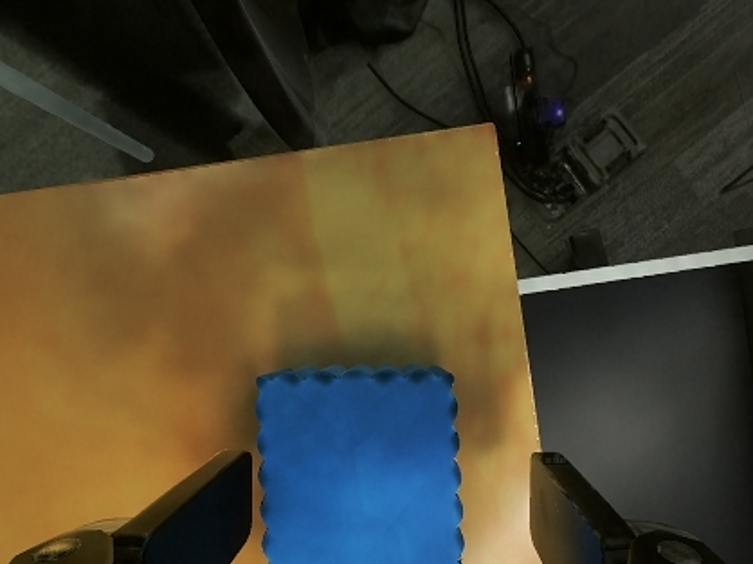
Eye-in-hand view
Prompt: my fingertips and pixel column 335, row 249: how far apart?
a) 296 millimeters
b) 108 millimeters
c) 179 millimeters
d) 65 millimeters
Response: d

Prompt: Please state the horizontal and vertical adjustment that aligns the gripper's axis with pixel column 130, row 512.
a) 77 millimeters to the left and 15 millimeters down
b) 77 millimeters to the right and 15 millimeters down
Response: a

Prompt: Suppose you drive the end effector forward by 30 millimeters. Would you still come up short of pixel column 130, row 512?
a) No
b) Yes
Response: a

